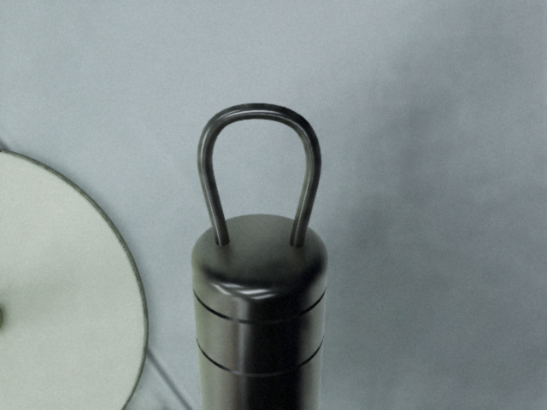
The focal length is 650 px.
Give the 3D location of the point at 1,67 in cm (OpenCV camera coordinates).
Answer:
(-10.9, -5.5, 26.0)

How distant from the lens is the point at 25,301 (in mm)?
274

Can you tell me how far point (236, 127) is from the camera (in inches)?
9.92

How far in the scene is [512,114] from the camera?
0.779ft

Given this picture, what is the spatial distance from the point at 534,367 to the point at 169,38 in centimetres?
19.1

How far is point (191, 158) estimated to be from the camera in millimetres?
257

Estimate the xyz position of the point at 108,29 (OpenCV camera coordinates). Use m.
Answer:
(-0.064, -0.068, 0.251)

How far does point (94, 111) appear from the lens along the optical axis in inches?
10.17

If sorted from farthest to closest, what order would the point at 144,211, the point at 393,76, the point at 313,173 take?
the point at 144,211, the point at 393,76, the point at 313,173

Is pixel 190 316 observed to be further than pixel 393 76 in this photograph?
Yes

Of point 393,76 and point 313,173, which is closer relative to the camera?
point 313,173

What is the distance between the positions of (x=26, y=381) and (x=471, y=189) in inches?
7.98

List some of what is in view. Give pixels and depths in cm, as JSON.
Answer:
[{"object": "steel kitchen utensil", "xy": [259, 346], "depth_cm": 6.9}]

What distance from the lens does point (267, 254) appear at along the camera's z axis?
6.9 cm

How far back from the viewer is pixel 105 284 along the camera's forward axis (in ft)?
0.879

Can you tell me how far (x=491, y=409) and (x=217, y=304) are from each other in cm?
22.6

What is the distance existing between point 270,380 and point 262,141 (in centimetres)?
18.5

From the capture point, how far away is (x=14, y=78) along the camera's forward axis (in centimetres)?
26.0
